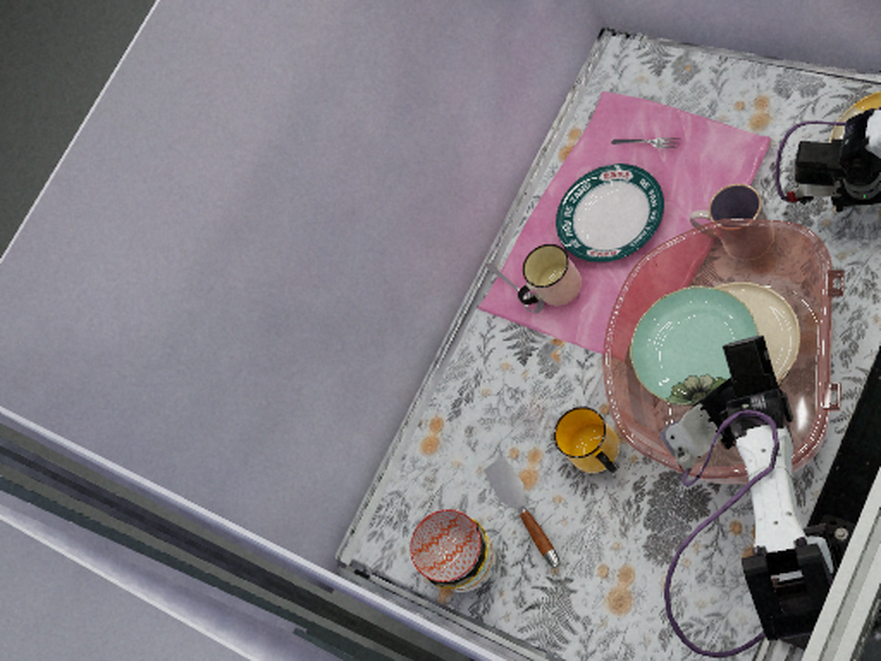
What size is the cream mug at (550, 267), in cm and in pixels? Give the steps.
True size ≈ 10.5 cm
Edge pixels: (548, 304), (552, 244)
Apparent size = sqrt((552 - 548)^2 + (304 - 244)^2) = 60 px
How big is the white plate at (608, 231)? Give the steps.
True size ≈ 20.0 cm
Edge pixels: (569, 252), (648, 173)
Apparent size = sqrt((648 - 569)^2 + (252 - 173)^2) = 112 px
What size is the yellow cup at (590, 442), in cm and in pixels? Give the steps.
True size ≈ 12.9 cm
Edge pixels: (562, 414), (617, 469)
Apparent size = sqrt((617 - 562)^2 + (469 - 414)^2) = 78 px
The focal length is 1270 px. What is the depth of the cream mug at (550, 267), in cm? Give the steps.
Depth = focal length * true size / apparent size = 1270 * 10.5 / 60 = 222.2 cm
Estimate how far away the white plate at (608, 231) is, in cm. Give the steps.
Depth = focal length * true size / apparent size = 1270 * 20.0 / 112 = 226.8 cm
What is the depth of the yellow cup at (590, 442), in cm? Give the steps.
Depth = focal length * true size / apparent size = 1270 * 12.9 / 78 = 210.0 cm
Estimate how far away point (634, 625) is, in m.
1.972
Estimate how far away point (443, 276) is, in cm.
230.1
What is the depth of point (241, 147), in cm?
179.9
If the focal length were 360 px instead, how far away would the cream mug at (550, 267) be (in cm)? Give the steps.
Depth = focal length * true size / apparent size = 360 * 10.5 / 60 = 63.0 cm
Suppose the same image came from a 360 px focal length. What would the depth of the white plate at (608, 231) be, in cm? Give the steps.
Depth = focal length * true size / apparent size = 360 * 20.0 / 112 = 64.3 cm
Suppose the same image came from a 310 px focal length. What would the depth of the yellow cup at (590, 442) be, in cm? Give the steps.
Depth = focal length * true size / apparent size = 310 * 12.9 / 78 = 51.3 cm
